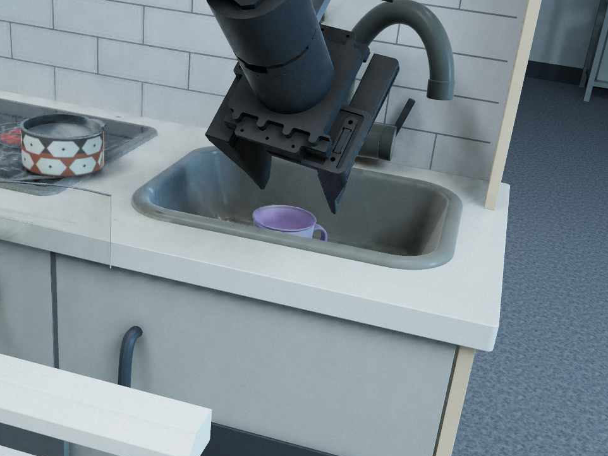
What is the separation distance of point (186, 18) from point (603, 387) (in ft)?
4.072

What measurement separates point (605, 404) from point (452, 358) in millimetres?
1190

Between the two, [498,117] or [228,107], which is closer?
[228,107]

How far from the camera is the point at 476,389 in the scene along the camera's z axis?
1519 mm

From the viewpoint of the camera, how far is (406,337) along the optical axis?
0.480 meters

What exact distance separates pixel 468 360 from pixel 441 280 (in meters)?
0.058

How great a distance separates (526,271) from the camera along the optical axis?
2.054m

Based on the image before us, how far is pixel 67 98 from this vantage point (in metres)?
0.789

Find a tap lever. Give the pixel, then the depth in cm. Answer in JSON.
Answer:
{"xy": [388, 134], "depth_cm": 67.2}

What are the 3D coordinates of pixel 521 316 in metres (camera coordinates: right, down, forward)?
(0.519, 0.212, 1.818)

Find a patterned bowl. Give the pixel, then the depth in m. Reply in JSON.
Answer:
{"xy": [59, 156], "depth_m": 0.580}

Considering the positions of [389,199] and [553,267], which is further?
[553,267]

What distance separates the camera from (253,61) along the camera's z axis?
1.522 feet

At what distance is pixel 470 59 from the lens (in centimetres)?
66.8

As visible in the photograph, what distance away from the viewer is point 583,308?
1891 millimetres

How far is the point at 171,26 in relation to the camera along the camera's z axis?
2.396ft

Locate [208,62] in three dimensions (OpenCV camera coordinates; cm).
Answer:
(-9.2, -15.9, 73.4)

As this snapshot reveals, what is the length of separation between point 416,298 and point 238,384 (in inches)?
5.63

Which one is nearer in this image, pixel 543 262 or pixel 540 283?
pixel 540 283
